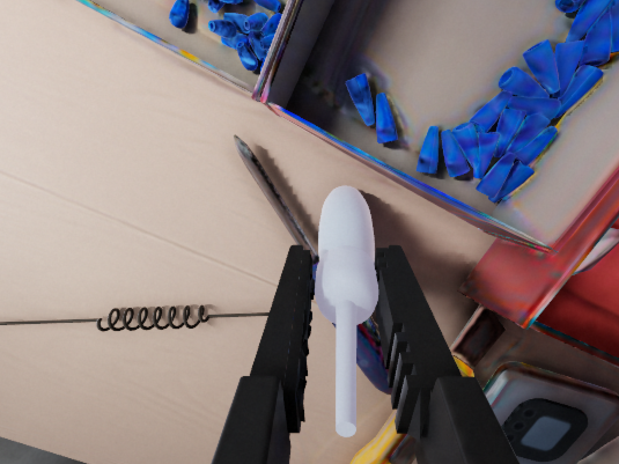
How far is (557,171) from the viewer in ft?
0.316

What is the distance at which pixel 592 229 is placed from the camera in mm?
81

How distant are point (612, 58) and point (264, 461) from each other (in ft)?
0.545

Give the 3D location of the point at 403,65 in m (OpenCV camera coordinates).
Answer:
(0.040, -0.070, 0.100)

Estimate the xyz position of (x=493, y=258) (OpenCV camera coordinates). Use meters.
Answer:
(0.090, 0.011, 0.123)

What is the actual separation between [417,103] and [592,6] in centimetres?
6.8

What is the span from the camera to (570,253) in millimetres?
86

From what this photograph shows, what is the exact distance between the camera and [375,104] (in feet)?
0.352

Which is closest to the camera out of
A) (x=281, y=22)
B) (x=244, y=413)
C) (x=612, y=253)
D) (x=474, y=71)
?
(x=244, y=413)

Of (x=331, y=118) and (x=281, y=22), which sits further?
(x=331, y=118)

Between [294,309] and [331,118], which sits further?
[331,118]

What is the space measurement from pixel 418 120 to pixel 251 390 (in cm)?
11.2

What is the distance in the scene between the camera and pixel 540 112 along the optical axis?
95mm

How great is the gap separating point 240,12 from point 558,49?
0.125m

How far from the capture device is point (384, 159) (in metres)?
0.116

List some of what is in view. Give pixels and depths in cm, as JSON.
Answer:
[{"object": "blue-handled screwdriver", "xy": [265, 188], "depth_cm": 11.8}, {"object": "white glue bottle", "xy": [353, 215], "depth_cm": 9.0}, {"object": "blue tapered block", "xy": [428, 145], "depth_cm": 10.6}, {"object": "black spring wire", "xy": [126, 325], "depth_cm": 15.7}]

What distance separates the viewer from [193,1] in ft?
0.328

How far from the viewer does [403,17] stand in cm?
9.3
